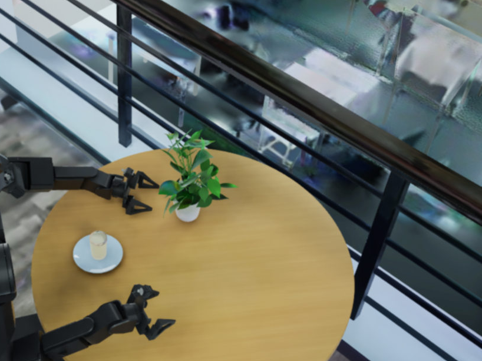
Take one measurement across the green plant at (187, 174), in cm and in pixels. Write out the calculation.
Actual size ≈ 26.6 cm
Endpoints: (167, 134), (204, 207)
Size in pixels = √((204 − 167)² + (207 − 134)²) = 82 px
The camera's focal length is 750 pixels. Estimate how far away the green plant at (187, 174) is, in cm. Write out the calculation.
Depth = focal length × actual size ÷ size in pixels = 750 × 26.6 ÷ 82 = 243.3 cm
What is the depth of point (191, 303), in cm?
230.1
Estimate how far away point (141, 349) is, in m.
2.183
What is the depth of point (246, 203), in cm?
259.6
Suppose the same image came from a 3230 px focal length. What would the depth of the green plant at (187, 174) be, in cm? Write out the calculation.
Depth = focal length × actual size ÷ size in pixels = 3230 × 26.6 ÷ 82 = 1047.8 cm
